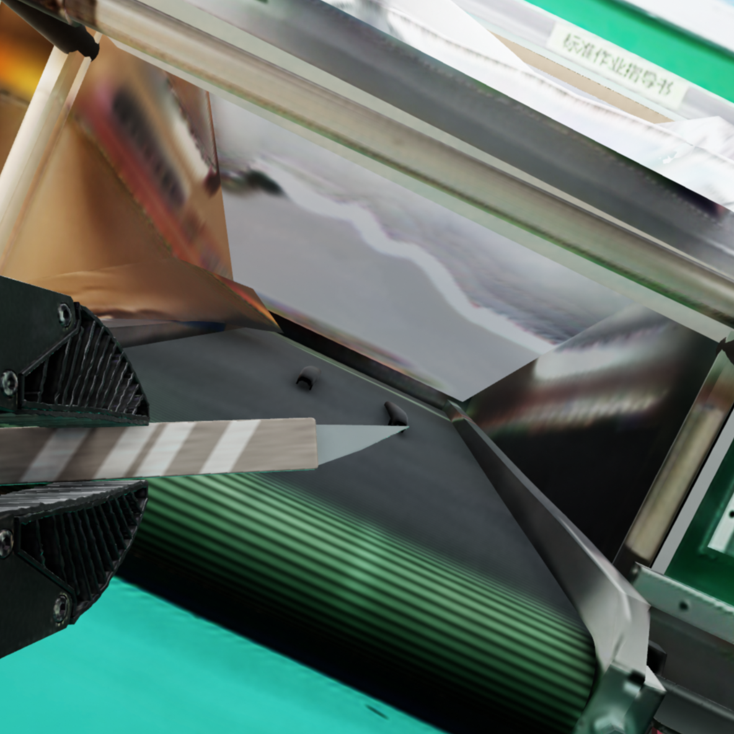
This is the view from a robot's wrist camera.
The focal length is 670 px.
[request] I need the actual distance from pixel (305, 728) to the white paper at (638, 141), not the on-screen one. Roughly is fine. Say it as you would aloud.
[reply] thirty-seven centimetres
[request] how far past pixel (30, 493) is the white paper at (638, 141), depth-wise
Roughly is fine. Say it as you would aloud.
[reply] twenty-one centimetres
[request] how far away is pixel (305, 728) from the camera in this shot
Roughly is fine. Say it as you would aloud.
[reply] thirty-seven centimetres
[request] What's the depth of pixel (145, 393) in this frame? Roughly is fine. Say it as you would aloud.
[reply] fifty-two centimetres
[request] how far away is pixel (138, 537) from pixel (30, 493)
Roughly is fine. Say it as you would aloud.
[reply] twenty-seven centimetres
[request] Can you tell how far pixel (425, 449) is from the camera? Roughly is fine. Say it as you would aloud.
[reply] eighty-eight centimetres
